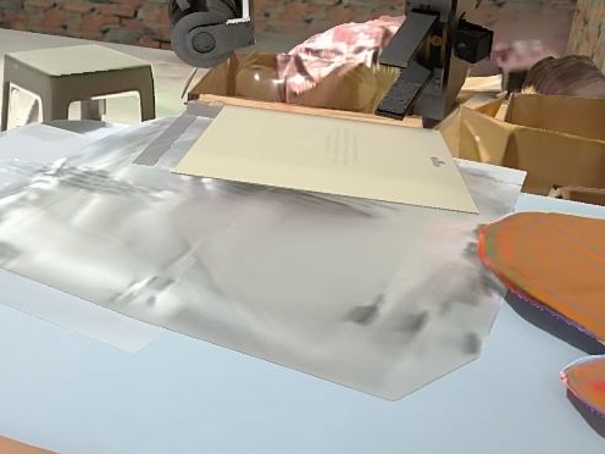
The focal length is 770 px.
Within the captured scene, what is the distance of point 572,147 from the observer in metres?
1.21

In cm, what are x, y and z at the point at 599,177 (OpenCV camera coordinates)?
(44.9, -7.6, 120.0)

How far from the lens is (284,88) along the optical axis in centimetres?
207.5

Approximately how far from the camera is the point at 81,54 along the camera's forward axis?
6.130 feet

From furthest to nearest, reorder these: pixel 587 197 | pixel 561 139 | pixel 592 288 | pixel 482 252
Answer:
pixel 561 139
pixel 587 197
pixel 482 252
pixel 592 288

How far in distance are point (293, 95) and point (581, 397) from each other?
1847 mm

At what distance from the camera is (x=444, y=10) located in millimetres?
646

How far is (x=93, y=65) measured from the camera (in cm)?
177.7

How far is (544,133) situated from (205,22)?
68.4 centimetres

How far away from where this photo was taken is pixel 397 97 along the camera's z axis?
0.64 metres

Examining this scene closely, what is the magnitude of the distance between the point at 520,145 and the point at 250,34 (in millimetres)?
638

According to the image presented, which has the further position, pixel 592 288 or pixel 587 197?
pixel 587 197

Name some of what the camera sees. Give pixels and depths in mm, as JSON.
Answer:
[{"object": "grey plastic stool", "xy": [87, 71], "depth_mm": 1729}, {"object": "flat beige rectangle", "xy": [273, 151], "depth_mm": 467}]

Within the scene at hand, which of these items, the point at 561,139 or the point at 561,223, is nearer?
the point at 561,223

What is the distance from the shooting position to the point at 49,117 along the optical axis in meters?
1.71

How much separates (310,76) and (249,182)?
1707 mm

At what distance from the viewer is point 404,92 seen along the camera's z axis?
2.111ft

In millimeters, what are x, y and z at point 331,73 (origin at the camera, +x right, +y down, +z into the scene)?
(77, -418, 2093)
